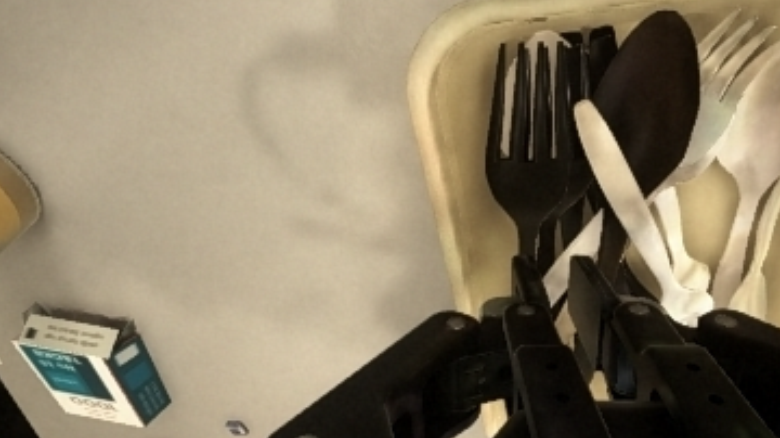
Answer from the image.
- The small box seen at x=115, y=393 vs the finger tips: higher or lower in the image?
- lower
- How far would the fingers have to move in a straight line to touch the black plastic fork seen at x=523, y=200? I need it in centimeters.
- 3.0 centimetres
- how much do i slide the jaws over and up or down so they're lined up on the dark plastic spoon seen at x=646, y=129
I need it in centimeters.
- 3.2 centimetres right; 5.1 centimetres up
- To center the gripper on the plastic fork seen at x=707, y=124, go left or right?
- right
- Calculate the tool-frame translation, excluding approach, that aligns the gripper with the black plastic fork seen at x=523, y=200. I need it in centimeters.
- 0.9 centimetres left; 2.7 centimetres up
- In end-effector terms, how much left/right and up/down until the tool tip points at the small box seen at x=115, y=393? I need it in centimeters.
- 26.3 centimetres left; 14.3 centimetres down
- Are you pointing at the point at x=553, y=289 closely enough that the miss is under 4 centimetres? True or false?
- true
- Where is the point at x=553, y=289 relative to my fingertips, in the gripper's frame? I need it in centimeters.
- 1.0 centimetres right; 2.1 centimetres down; 3.8 centimetres forward
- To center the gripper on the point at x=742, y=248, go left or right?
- right
